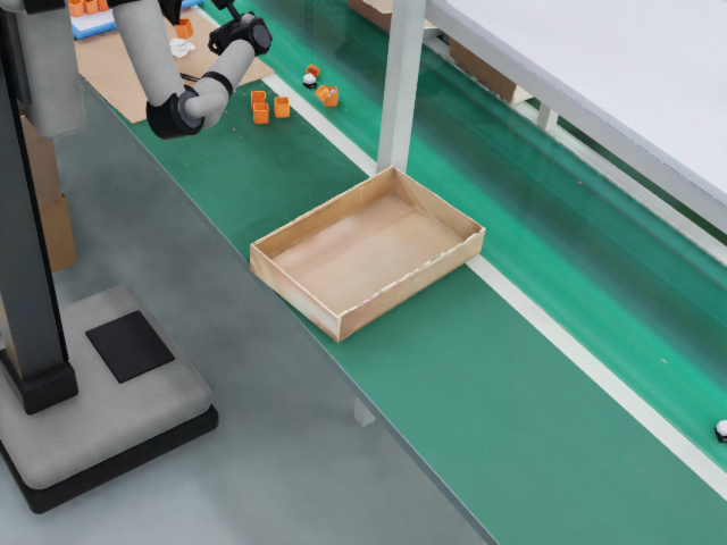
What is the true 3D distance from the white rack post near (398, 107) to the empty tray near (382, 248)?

Approximately 0.27 m

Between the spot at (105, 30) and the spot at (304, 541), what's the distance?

Approximately 1.32 m

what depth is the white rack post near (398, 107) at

Approximately 1.93 m

